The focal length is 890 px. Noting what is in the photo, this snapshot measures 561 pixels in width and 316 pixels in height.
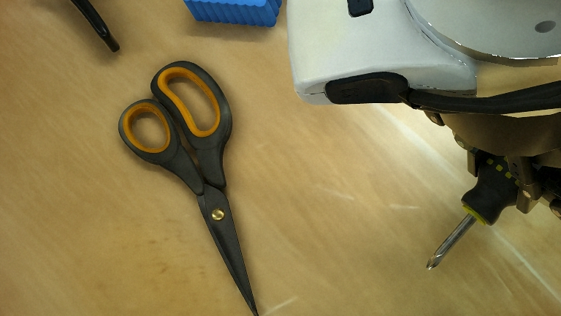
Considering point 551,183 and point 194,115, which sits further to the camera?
point 194,115

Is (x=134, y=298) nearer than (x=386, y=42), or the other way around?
(x=386, y=42)

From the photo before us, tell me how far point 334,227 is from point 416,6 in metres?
0.28

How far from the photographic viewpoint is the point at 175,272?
1.872 feet

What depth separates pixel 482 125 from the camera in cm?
35.1

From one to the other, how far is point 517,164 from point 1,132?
1.268ft

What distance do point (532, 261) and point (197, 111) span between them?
0.795 feet

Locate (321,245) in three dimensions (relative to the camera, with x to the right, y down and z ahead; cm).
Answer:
(2.5, 5.5, 55.6)

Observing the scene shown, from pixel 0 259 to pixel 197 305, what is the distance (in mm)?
146

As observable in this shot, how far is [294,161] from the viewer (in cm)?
58.1

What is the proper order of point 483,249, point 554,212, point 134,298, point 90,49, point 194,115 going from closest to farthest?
point 554,212, point 483,249, point 134,298, point 194,115, point 90,49

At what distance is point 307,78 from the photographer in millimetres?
319

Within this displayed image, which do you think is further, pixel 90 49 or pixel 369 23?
pixel 90 49

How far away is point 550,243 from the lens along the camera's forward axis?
526mm

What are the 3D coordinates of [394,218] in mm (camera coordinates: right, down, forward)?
(71, 38, 552)

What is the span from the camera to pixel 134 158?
60.8 centimetres

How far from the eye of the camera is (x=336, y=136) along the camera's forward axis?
1.908ft

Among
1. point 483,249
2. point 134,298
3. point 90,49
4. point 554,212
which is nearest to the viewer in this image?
point 554,212

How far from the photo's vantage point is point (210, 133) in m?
0.59

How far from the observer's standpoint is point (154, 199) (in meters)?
0.59

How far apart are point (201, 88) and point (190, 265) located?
12.3 centimetres

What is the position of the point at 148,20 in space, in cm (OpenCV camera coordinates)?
(-9.7, -10.0, 64.8)

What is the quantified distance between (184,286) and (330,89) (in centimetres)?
27.9
